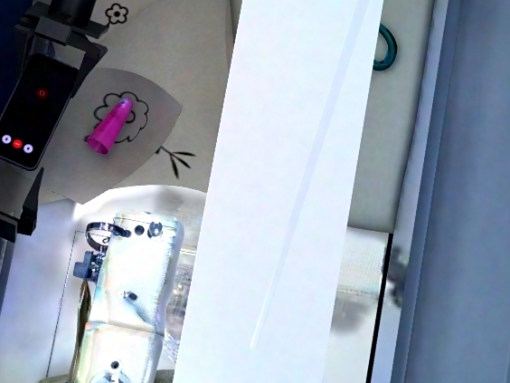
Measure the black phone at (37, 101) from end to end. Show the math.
Real span ≈ 16.0 cm
Edge pixels: (8, 162), (57, 60)
Span in pixels = √((57 - 8)² + (162 - 60)²) = 113 px
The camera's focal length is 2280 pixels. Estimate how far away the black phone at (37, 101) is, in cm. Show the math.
Depth = focal length × real span / span in pixels = 2280 × 16.0 / 113 = 322.8 cm
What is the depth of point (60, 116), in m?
3.08
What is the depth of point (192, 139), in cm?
325.7
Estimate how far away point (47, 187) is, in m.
3.23
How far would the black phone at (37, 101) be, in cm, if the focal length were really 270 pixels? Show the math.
Depth = focal length × real span / span in pixels = 270 × 16.0 / 113 = 38.2 cm
